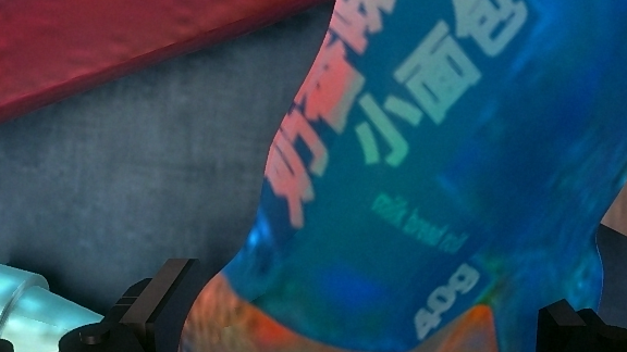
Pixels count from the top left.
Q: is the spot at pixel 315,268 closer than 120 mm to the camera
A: Yes
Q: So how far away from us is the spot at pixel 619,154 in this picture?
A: 114 mm
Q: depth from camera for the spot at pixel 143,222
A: 170 mm
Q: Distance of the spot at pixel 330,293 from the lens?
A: 93 mm
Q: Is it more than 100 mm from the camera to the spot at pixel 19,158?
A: Yes
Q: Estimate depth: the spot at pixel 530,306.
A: 116 mm
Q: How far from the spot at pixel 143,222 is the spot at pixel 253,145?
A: 36 mm
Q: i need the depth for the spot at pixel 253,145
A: 165 mm
